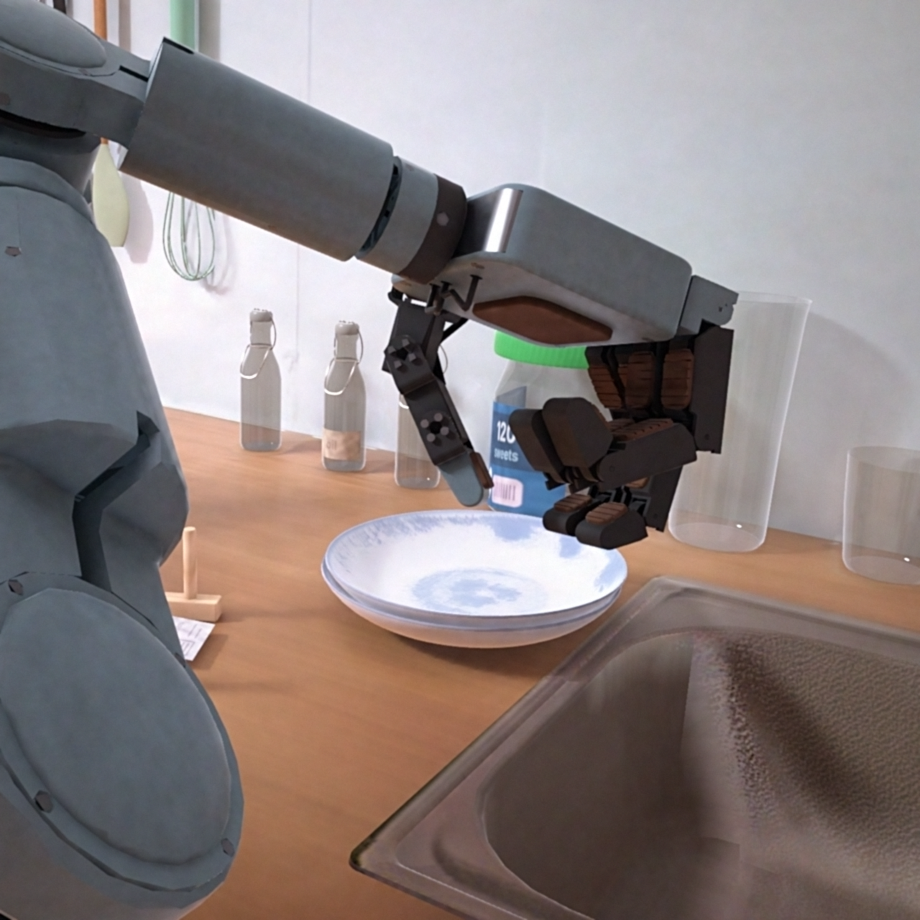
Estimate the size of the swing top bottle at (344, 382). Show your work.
True size ≈ 15.4 cm
Opposite edges: (342, 472), (347, 322)
Size in pixels = √((347 − 342)² + (472 − 322)²) = 150 px
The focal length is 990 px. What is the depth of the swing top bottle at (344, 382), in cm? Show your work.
Distance = focal length × true size ÷ size in pixels = 990 × 15.4 ÷ 150 = 101.6 cm
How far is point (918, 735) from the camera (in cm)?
65.3
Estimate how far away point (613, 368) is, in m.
0.47
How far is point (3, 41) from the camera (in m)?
0.30
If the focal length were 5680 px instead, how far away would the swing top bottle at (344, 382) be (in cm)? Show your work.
Distance = focal length × true size ÷ size in pixels = 5680 × 15.4 ÷ 150 = 583.1 cm
